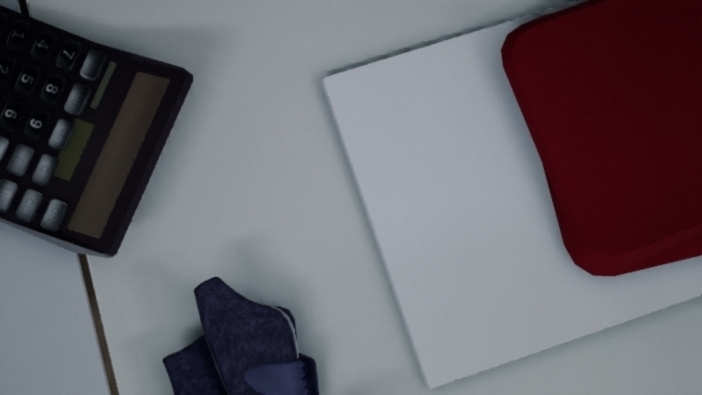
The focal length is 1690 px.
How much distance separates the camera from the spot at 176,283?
991 millimeters

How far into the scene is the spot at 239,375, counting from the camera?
950 millimeters

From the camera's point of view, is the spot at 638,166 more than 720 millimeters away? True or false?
true

